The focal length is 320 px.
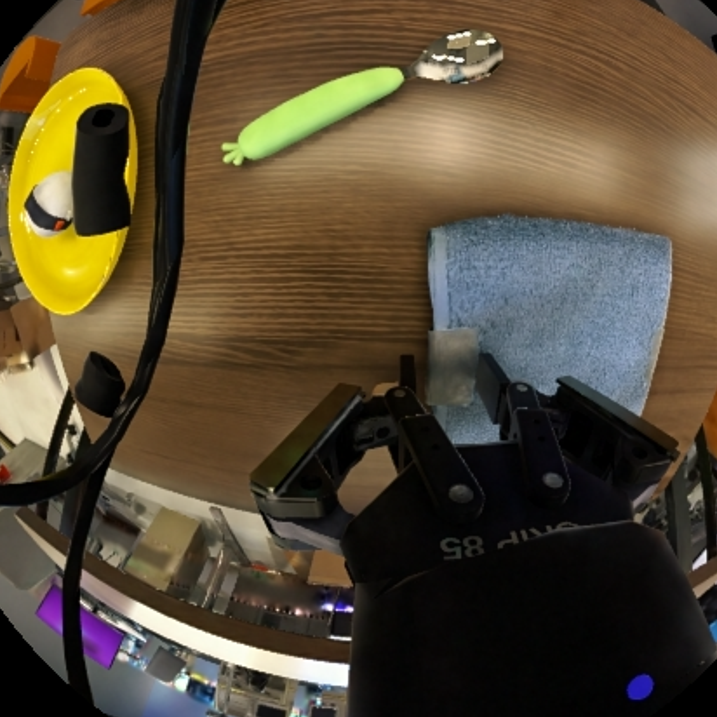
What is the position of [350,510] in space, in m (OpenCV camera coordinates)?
(-0.008, 0.123, 0.240)

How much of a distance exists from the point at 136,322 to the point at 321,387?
141 millimetres

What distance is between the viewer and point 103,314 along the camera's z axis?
19.1cm

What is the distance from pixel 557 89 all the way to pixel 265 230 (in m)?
0.18

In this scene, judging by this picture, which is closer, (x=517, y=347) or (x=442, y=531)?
(x=442, y=531)

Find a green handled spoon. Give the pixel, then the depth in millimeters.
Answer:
(362, 87), 109 millimeters

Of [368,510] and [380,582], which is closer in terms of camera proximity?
[380,582]

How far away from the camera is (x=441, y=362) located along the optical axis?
0.564 feet

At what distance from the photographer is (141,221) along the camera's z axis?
160 mm

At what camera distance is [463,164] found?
0.436 ft

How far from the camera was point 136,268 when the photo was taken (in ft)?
0.57

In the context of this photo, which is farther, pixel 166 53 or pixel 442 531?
pixel 166 53

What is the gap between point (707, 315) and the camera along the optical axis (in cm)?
14.0

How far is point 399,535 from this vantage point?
0.07 metres

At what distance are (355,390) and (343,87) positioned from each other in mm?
134

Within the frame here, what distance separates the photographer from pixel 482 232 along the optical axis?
0.14m

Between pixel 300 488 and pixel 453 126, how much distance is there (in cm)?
16.8

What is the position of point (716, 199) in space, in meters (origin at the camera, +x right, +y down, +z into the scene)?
(0.258, -0.111, 0.103)
